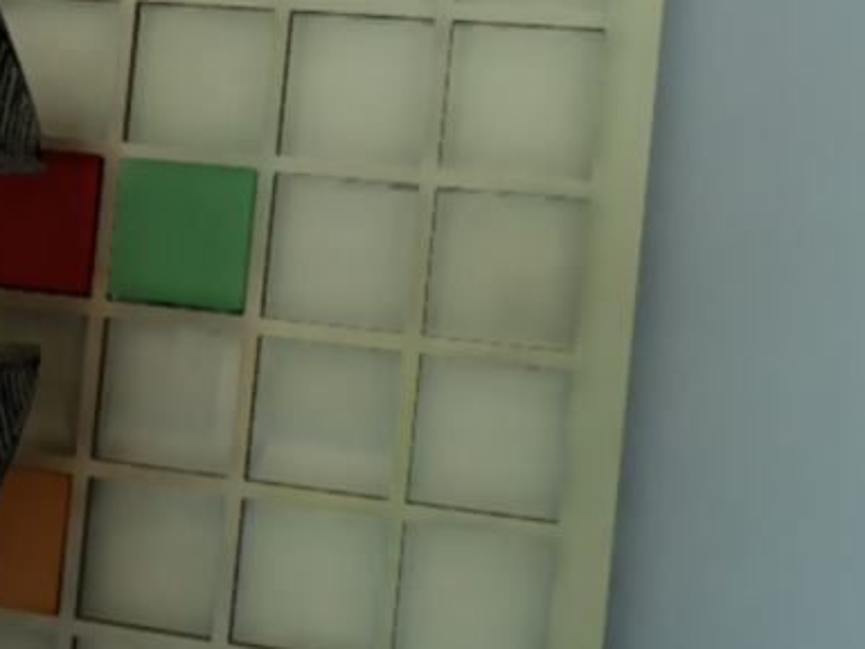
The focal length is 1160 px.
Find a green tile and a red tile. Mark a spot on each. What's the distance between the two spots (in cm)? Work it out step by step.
Green tile: pixel (203, 233), depth ≈ 20.8 cm
Red tile: pixel (61, 239), depth ≈ 21.3 cm
Offset in the image plane ≈ 2.7 cm
Depth offset = 21.3 - 20.8 = 0.5 cm
Straight-line distance = √(offset in the image plane² + depth offset²) = √(2.7² + 0.5²) = 2.7 cm
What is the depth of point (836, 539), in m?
0.193
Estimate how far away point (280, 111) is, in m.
0.207
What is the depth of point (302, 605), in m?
0.206
